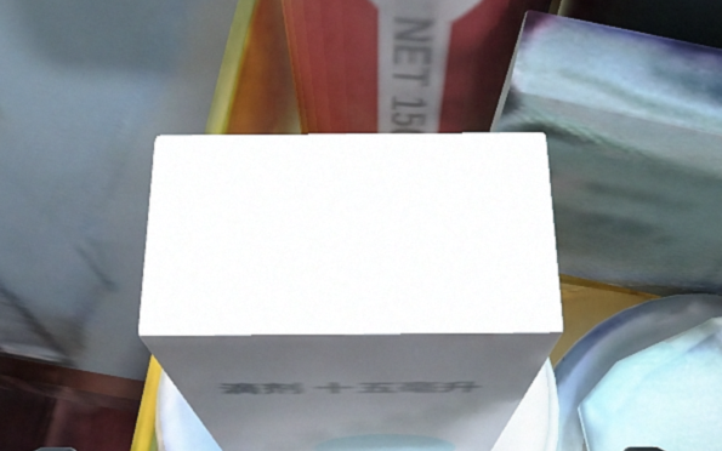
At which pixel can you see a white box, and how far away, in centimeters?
[386, 370], 10.5 centimeters

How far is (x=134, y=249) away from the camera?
1.986 feet

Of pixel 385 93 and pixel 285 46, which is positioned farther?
pixel 285 46

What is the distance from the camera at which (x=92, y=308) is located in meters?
0.780

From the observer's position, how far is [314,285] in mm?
96

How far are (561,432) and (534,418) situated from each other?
1.29 inches

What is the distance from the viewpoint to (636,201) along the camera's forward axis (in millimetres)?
193

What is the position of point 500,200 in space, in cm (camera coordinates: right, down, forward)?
(1.5, -0.3, 10.0)

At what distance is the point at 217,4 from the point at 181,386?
240 mm

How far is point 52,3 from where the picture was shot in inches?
13.67

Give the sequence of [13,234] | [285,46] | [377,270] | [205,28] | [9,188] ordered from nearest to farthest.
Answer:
[377,270], [285,46], [205,28], [9,188], [13,234]

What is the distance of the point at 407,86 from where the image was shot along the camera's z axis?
0.680 ft

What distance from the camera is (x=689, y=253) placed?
0.207m

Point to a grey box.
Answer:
(659, 123)

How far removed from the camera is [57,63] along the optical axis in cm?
39.0

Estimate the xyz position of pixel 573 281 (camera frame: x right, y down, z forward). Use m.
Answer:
(0.054, 0.014, 0.234)

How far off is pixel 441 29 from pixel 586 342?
8.1 centimetres

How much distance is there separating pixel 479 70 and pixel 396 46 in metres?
0.023

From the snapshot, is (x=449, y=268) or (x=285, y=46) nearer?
(x=449, y=268)
